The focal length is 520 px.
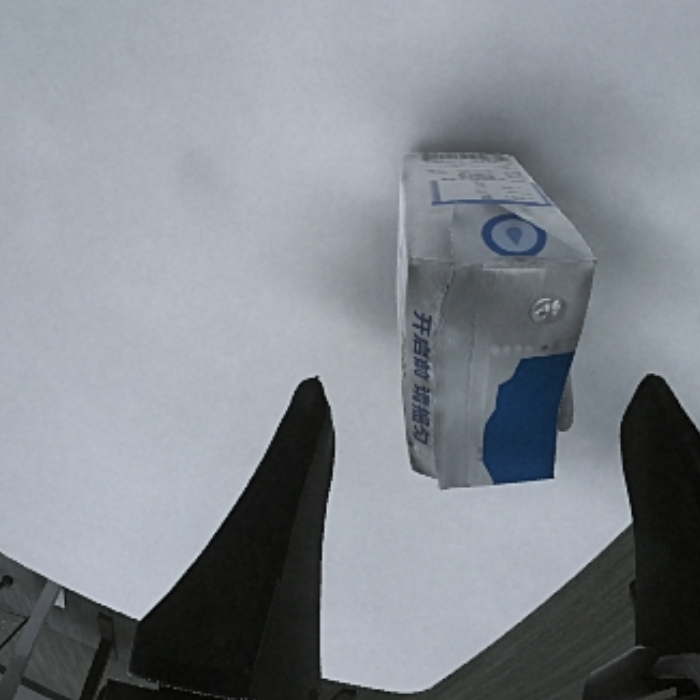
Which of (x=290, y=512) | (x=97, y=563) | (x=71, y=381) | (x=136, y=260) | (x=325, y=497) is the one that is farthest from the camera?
(x=97, y=563)

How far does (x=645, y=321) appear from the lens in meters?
0.208

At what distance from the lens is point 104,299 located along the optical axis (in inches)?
9.26

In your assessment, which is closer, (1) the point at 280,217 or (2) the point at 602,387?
(1) the point at 280,217

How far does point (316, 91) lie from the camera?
17.5 cm

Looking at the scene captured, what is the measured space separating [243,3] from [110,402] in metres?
0.212

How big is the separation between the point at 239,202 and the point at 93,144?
0.073 meters

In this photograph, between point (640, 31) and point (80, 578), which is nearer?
point (640, 31)

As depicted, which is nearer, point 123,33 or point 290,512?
point 290,512

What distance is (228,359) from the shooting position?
0.244 meters

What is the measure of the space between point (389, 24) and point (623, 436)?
0.156m

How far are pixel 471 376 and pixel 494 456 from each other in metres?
0.024

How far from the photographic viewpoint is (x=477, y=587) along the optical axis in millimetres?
327

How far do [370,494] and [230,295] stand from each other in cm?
13.5

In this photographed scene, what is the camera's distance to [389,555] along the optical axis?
31.3 centimetres

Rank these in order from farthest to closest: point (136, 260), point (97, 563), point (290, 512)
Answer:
point (97, 563) > point (136, 260) > point (290, 512)

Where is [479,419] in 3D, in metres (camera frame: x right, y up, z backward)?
(0.029, -0.016, -0.113)

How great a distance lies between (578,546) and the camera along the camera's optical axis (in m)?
0.296

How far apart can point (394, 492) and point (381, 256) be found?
0.138m

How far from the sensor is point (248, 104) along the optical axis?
0.592 feet

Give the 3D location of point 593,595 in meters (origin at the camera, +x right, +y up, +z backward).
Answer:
(0.844, -0.913, -1.591)

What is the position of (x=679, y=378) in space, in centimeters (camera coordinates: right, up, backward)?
(16.3, -1.7, -22.2)

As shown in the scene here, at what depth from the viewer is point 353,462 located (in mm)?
271
